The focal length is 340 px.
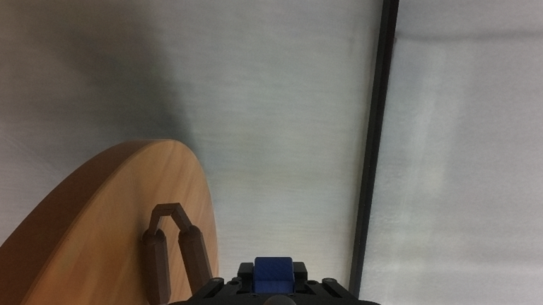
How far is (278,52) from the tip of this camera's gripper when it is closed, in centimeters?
34.9

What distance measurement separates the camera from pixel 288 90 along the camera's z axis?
19.43 inches

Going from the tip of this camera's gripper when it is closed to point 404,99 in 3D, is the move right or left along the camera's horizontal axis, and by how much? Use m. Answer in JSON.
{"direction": "right", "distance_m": 0.185}

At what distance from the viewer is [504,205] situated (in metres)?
0.53

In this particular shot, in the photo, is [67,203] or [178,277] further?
[178,277]

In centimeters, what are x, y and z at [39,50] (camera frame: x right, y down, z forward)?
(-32.3, -14.3, 47.4)

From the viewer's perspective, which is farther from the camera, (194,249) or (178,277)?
(178,277)

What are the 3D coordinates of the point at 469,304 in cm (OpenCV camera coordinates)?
(35.4, 27.2, 60.6)

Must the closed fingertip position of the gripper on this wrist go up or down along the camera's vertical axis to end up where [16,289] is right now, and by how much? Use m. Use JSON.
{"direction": "up", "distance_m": 0.022}

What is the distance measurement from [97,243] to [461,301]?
0.64 metres

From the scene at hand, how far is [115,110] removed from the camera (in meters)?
0.51

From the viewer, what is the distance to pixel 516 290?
1.950 feet

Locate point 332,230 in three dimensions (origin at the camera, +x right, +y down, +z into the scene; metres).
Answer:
(0.105, 0.134, 0.580)

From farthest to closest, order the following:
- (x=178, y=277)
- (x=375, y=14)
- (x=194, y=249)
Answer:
(x=375, y=14)
(x=178, y=277)
(x=194, y=249)

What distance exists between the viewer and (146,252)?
0.765 ft

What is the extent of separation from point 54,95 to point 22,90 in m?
0.04

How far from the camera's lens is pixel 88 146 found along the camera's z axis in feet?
1.72

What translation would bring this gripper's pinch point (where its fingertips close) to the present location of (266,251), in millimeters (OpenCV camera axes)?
(-9, 100, 397)

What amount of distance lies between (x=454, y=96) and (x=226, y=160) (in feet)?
1.12

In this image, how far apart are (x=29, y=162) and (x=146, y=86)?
233 mm

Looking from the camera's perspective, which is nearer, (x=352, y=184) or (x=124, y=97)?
(x=124, y=97)

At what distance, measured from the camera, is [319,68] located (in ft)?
1.58

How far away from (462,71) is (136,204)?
44.1 centimetres

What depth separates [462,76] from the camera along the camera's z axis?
0.46 metres

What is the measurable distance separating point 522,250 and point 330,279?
557mm

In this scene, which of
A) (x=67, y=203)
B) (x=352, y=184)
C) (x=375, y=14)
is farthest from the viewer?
(x=352, y=184)

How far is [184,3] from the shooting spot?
452 mm
